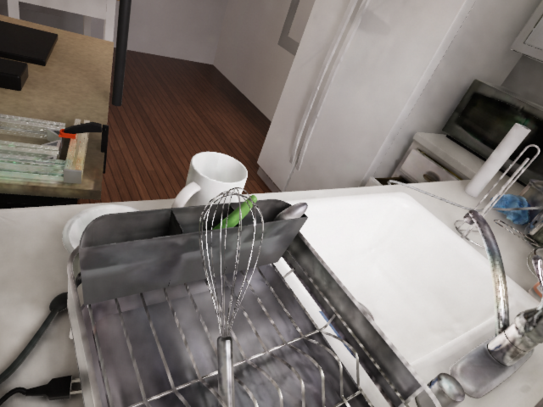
Prompt: Along the viewing direction, how far away is the silver faucet @ (x=490, y=370)?
Response: 58.3 centimeters

Prompt: what is distance of the power cord @ (x=52, y=393) to the camera
Response: 36.4 centimeters

Prompt: The metal whisk @ (x=223, y=342) is how far from the camera?
Response: 36.8 centimeters

Prompt: Tell me how far into the scene the spot at pixel (x=402, y=178) sits, measured from the camera.
Response: 185.4 centimeters

Prompt: Find the distance between the spot at pixel (x=253, y=263) and the camera.
Response: 53.8 centimeters

Prompt: the camera and the spot at pixel (x=65, y=367) more than 70 centimeters apart? True or false?
Response: False

Prompt: What's the distance from my viewpoint to the spot at pixel (x=394, y=363)?
Response: 42.7 centimeters

